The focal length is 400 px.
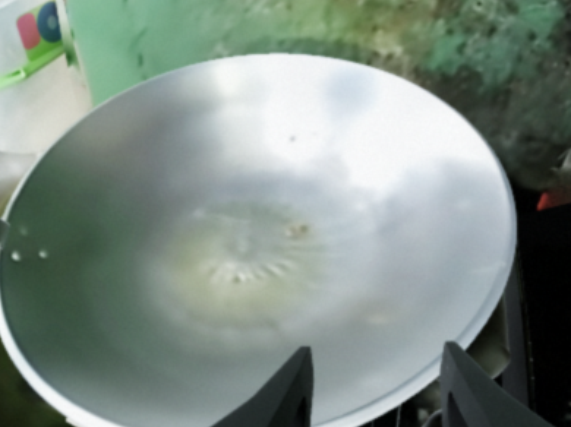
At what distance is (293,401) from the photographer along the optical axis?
86 millimetres

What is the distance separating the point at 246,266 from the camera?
29.0 centimetres

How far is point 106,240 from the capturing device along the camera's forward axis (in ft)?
0.911

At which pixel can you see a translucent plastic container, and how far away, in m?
[22,62], 0.513 m

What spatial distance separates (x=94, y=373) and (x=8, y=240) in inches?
4.46

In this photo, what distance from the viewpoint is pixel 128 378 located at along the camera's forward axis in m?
0.179

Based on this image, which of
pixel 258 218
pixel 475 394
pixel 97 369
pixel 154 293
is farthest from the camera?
pixel 258 218

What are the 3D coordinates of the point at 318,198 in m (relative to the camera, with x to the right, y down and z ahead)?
(0.026, -0.012, 0.321)

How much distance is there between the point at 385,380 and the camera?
146 mm

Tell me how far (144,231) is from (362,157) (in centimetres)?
18.4

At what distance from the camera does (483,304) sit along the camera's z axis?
0.156 meters

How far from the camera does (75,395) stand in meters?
0.147

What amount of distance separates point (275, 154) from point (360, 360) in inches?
8.47

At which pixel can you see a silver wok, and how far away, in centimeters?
[232, 157], 35.1 centimeters

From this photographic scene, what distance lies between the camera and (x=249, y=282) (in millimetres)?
277

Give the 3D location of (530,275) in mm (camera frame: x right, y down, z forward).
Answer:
(192, 46, 268)

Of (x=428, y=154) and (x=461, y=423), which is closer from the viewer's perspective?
(x=461, y=423)

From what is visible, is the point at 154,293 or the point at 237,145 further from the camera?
the point at 237,145

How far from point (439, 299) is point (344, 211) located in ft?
0.418
